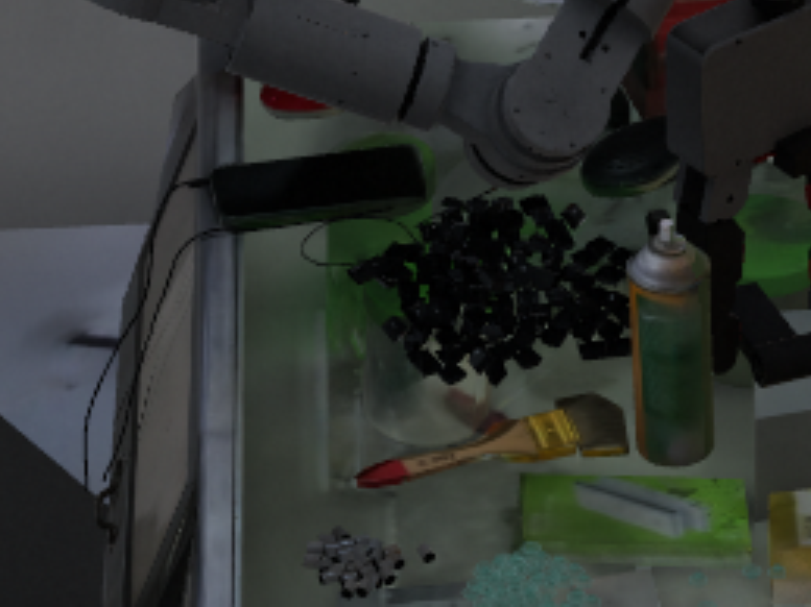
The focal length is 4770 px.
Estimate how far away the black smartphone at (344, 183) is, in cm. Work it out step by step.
Actual span ≈ 17.4 cm
Edges: (213, 200), (425, 173)
Apparent span = √((425 - 213)² + (200 - 173)²) = 214 px
Distance from the camera = focal length × actual span / apparent span = 4770 × 17.4 / 214 = 387.8 cm
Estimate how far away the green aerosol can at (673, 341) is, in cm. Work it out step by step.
Actual span ≈ 5.7 cm
Edges: (632, 343), (710, 341)
Apparent span = √((710 - 632)² + (343 - 341)²) = 78 px
Distance from the camera = focal length × actual span / apparent span = 4770 × 5.7 / 78 = 348.6 cm
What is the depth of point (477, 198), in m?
3.826
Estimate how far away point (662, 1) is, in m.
3.360
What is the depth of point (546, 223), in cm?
380.5
